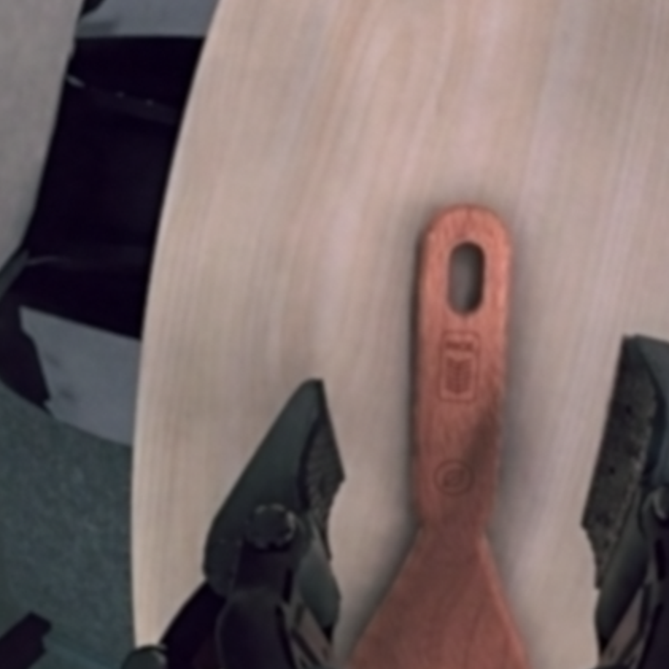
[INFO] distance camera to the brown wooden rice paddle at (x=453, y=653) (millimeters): 165
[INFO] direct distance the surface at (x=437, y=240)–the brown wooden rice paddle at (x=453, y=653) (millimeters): 138
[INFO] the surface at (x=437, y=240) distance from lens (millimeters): 145
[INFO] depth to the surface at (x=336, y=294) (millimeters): 165
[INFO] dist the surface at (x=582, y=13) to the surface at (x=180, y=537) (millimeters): 224
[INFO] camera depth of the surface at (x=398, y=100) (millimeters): 152
